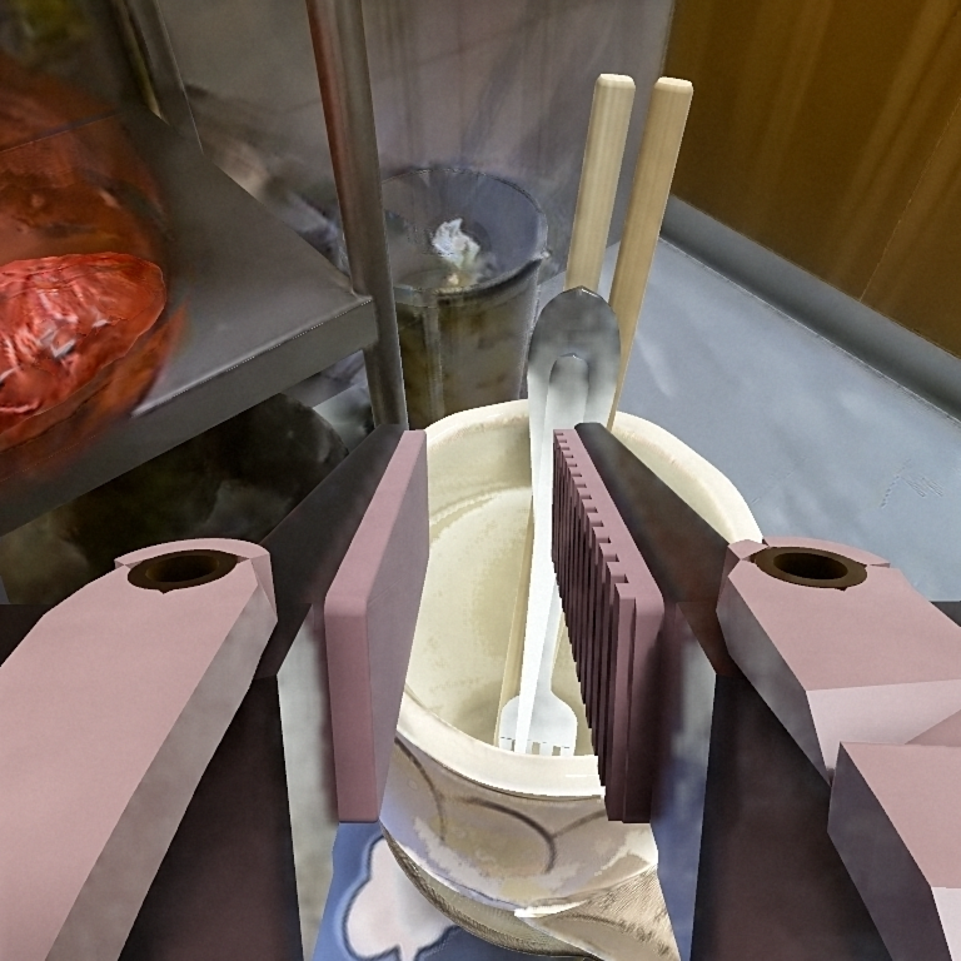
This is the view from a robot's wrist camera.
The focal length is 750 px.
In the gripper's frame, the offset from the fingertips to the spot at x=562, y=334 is 1.4 cm to the right, 1.8 cm up and 4.8 cm forward.
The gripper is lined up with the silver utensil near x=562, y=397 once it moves 1.5 cm to the right and 0.6 cm up.
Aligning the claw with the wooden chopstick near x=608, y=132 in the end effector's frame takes 2.0 cm to the right and 5.3 cm up.
